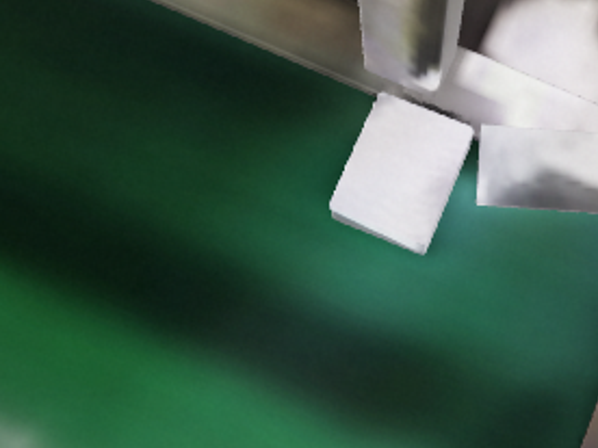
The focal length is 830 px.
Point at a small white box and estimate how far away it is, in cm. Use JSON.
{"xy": [369, 195], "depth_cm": 58.6}
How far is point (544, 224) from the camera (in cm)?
62.1
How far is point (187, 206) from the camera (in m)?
0.62
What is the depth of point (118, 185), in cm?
62.0
